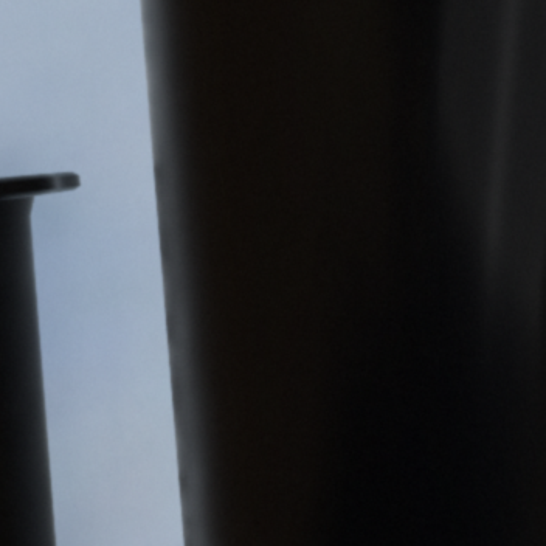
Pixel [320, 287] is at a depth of 7 centimetres.
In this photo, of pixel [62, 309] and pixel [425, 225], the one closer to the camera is pixel [425, 225].
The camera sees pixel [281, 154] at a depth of 6 centimetres.
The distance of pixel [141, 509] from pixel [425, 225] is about 17 centimetres.
